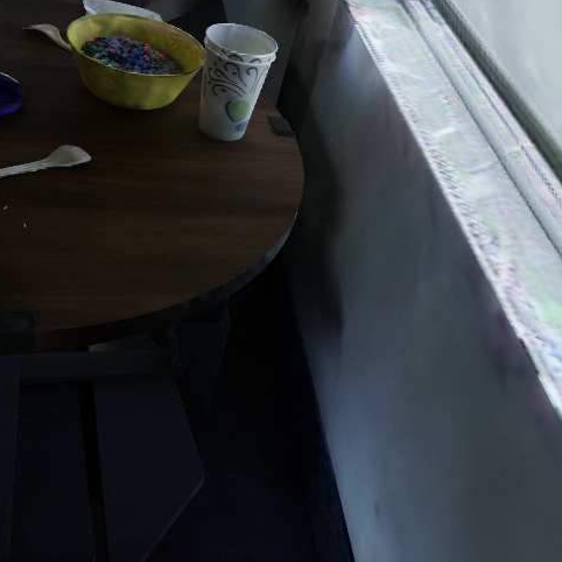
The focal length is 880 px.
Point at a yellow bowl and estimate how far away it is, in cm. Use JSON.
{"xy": [126, 83], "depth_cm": 106.8}
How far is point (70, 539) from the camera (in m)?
1.102
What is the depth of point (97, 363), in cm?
133.8
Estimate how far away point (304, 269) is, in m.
2.287
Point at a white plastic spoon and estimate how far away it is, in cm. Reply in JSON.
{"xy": [61, 157], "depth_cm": 98.9}
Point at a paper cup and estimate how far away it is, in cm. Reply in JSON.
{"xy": [245, 44], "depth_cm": 110.8}
